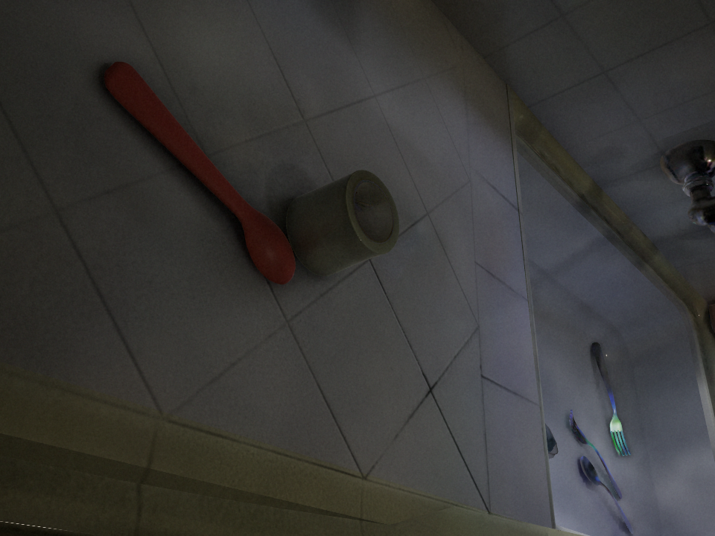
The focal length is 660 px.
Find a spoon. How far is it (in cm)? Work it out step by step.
Position in the image: (255, 225)
Endpoints: (113, 63), (292, 277)
Apparent size = sqrt((292 - 113)**2 + (277 - 63)**2) = 279 px
Actual size ~ 15.5 cm
Distance = focal length * actual size / apparent size = 660 * 15.5 / 279 = 36.7 cm
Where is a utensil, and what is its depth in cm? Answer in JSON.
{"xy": [615, 428], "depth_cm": 120.1}
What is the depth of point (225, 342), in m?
0.351
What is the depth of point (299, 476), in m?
0.364
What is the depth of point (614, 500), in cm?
108.9
